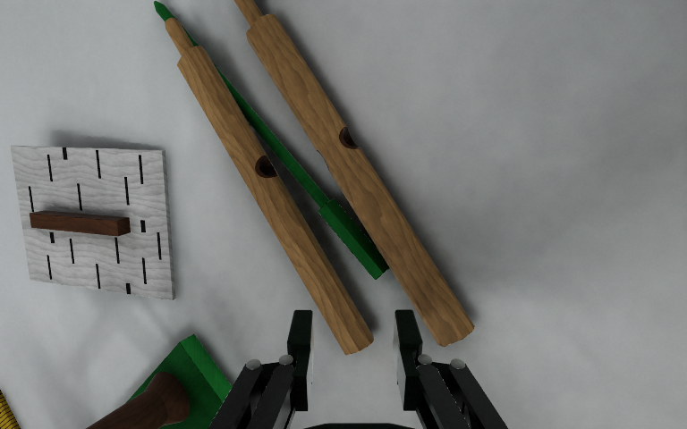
### I need the width of the rafter at (211,89). Give it in centimeters.
1.7 cm, roughly.

### Can u tell how long the rafter at (211,89) is
Give it in centimeters.
I'd guess 18.9 cm.

### Which is nearer in depth, the green rod or the square panel?
The green rod is in front.

